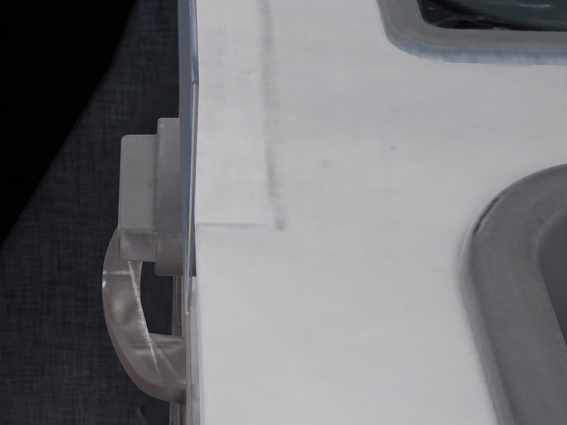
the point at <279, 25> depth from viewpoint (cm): 37.3
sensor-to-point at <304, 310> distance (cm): 27.5
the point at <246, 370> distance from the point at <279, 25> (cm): 13.1
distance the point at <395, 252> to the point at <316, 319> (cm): 2.7
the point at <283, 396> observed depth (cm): 25.5
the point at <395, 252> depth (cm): 29.3
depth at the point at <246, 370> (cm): 26.0
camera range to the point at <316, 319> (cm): 27.3
